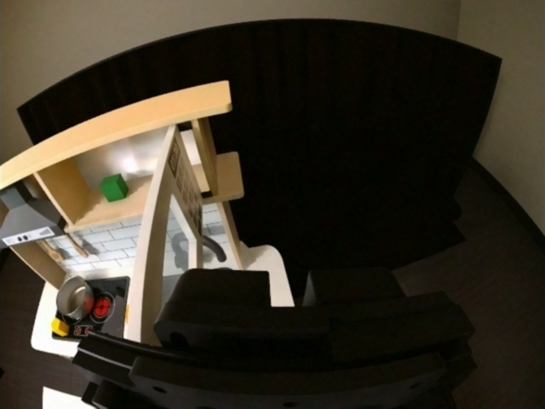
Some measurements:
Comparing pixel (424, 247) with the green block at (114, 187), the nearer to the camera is the green block at (114, 187).
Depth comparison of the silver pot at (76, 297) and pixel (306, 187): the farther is pixel (306, 187).
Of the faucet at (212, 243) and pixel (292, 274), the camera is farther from pixel (292, 274).
